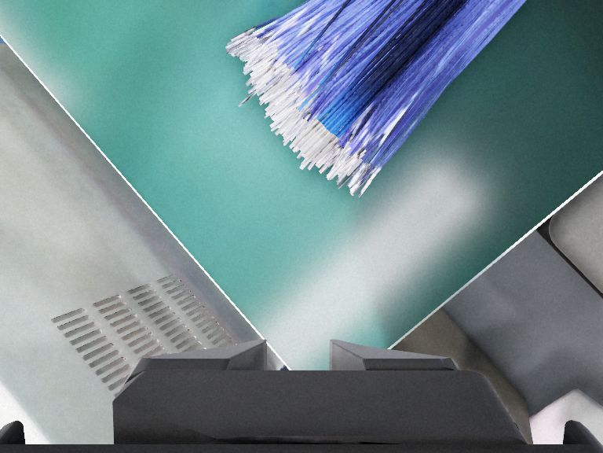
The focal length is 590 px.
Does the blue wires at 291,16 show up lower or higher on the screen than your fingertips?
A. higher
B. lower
A
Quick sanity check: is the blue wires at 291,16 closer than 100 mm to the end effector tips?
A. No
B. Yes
A
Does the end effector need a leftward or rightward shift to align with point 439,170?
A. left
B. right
B
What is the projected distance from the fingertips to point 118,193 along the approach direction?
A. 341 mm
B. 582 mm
A
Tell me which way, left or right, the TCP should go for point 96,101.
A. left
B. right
A
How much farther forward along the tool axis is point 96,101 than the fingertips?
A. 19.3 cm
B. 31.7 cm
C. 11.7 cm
A
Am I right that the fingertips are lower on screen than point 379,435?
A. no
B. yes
A
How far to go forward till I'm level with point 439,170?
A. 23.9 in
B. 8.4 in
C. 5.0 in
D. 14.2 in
C
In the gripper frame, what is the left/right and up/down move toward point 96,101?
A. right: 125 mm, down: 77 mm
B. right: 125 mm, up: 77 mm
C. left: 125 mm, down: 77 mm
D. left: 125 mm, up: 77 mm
D
